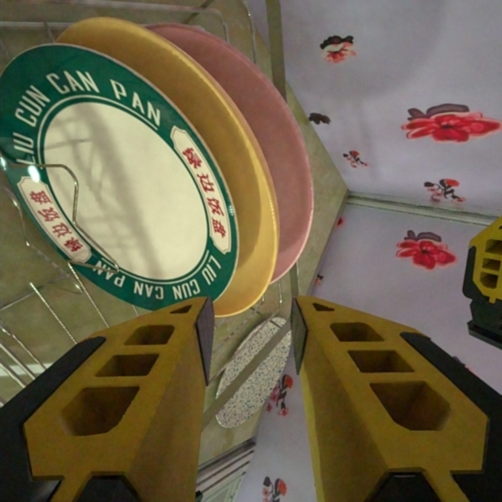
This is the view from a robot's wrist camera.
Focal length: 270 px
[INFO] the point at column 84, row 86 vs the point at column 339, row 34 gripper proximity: the point at column 84, row 86
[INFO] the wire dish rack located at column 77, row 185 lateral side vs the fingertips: left
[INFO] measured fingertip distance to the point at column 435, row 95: 41.3 centimetres
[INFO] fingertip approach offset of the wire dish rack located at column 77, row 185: 8.7 centimetres
